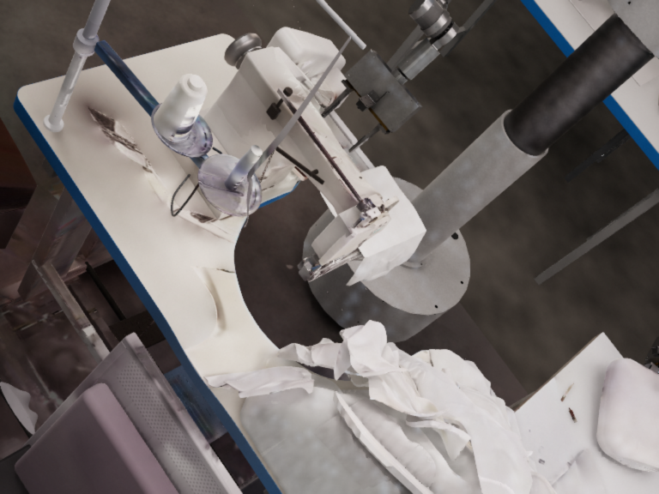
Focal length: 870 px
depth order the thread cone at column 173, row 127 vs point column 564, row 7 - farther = point column 564, row 7
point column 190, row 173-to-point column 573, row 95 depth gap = 28 centimetres
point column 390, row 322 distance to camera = 268 centimetres
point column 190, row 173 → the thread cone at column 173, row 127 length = 37 centimetres
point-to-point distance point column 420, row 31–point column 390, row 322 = 126 centimetres
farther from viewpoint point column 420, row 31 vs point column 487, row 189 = point column 420, row 31
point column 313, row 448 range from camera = 150 centimetres
